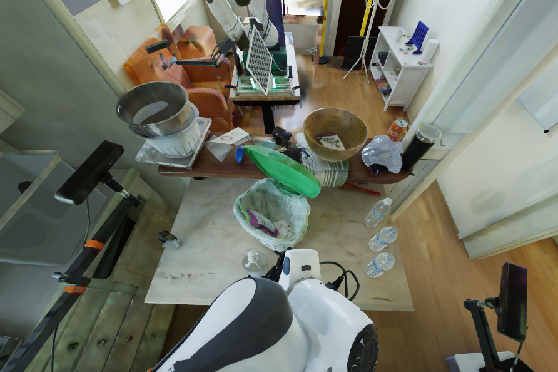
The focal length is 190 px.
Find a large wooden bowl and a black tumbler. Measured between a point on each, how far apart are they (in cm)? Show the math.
Large wooden bowl: at (338, 141), depth ≈ 92.9 cm
Black tumbler: at (408, 163), depth ≈ 84.8 cm
Difference in the image plane ≈ 32.2 cm
Depth difference = 92.9 - 84.8 = 8.1 cm
Straight-line distance = sqrt(difference in the image plane^2 + depth difference^2) = sqrt(32.2^2 + 8.1^2) = 33.2 cm
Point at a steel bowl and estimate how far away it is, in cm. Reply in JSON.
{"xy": [174, 110], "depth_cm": 85.7}
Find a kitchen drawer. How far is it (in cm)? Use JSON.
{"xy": [117, 364], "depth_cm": 101.0}
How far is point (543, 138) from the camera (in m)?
1.257
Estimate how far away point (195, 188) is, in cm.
99.6
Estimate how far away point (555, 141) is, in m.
1.196
